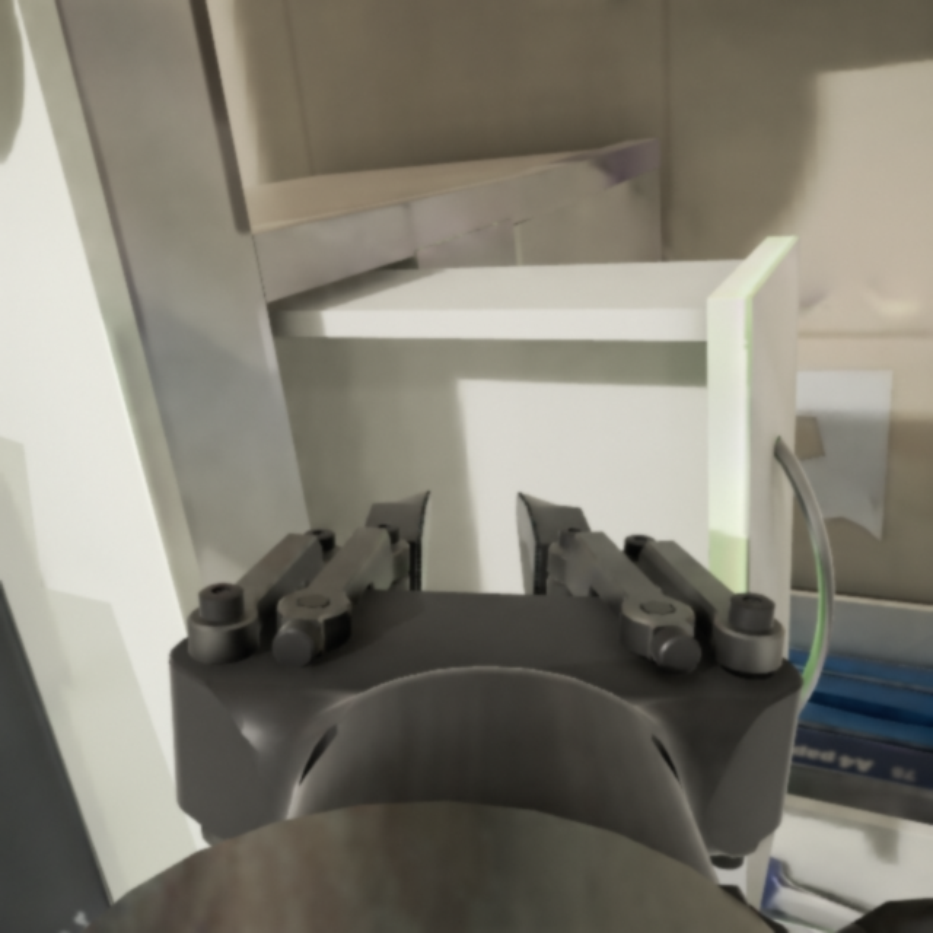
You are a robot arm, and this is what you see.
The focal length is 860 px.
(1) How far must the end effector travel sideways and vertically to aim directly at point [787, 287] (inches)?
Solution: Correction is 5.3 in to the right and 2.0 in up.
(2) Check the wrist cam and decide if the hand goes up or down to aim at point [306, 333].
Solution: That's a move up.
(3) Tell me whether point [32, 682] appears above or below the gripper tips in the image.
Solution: In the image, point [32, 682] is below the gripper tips.
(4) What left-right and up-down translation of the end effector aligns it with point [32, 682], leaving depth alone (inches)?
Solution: 8.0 in to the left and 5.1 in down, then it's aligned.
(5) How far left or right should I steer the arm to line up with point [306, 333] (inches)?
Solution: That's 2.9 in to the left.
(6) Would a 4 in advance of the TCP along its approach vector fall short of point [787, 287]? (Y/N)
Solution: Y
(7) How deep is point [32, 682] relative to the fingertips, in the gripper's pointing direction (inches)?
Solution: Estimated 5.2 in.
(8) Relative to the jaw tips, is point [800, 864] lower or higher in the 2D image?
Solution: Point [800, 864] is lower in the 2D image.
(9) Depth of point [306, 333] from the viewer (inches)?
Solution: It's roughly 15.5 in from the lens.
